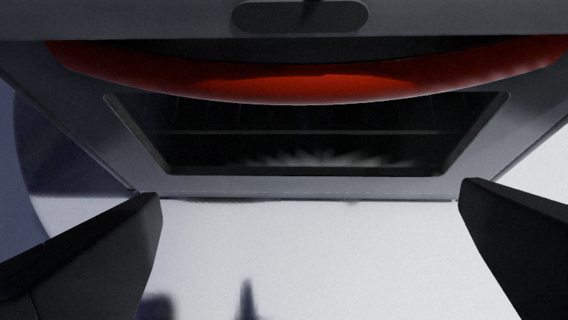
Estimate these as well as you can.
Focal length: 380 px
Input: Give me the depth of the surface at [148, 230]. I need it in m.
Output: The depth is 0.098 metres.
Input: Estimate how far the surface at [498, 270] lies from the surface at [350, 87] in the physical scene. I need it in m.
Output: About 0.116 metres.
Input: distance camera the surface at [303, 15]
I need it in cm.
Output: It's 14.5 centimetres away.
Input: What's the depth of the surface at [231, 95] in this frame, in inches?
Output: Maybe 7.9 inches.
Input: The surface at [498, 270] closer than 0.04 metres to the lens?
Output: No.
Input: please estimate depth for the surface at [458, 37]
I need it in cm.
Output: Around 19.3 centimetres.
